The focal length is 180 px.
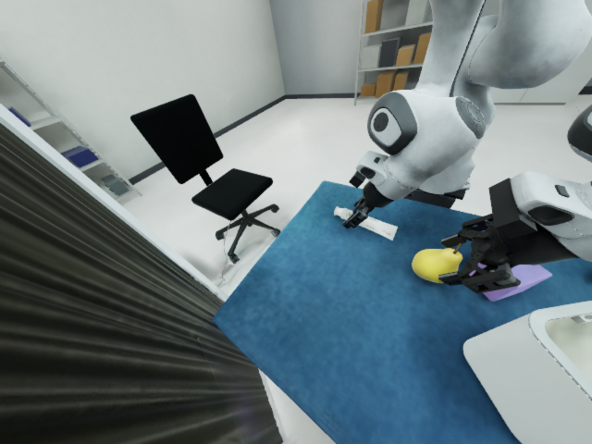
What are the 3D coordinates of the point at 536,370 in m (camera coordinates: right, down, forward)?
(0.273, 0.169, 0.204)

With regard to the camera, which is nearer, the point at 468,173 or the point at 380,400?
the point at 380,400

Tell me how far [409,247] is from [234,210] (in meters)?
0.934

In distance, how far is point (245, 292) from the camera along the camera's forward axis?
46.0cm

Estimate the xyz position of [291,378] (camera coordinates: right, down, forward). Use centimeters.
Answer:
(-0.8, 29.1, 33.2)

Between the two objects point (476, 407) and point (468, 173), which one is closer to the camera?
point (476, 407)

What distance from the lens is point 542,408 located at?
0.205 meters

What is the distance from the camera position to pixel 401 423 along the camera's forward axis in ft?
0.906

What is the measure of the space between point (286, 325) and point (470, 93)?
708mm

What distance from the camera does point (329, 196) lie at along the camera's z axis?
662 millimetres

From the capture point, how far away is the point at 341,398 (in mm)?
305

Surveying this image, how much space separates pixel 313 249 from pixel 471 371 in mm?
370

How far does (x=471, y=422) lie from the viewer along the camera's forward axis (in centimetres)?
26.6

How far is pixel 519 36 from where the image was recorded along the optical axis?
312mm

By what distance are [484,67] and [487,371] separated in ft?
1.839

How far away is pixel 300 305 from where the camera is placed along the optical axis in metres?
0.417

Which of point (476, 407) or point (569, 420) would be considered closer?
point (569, 420)
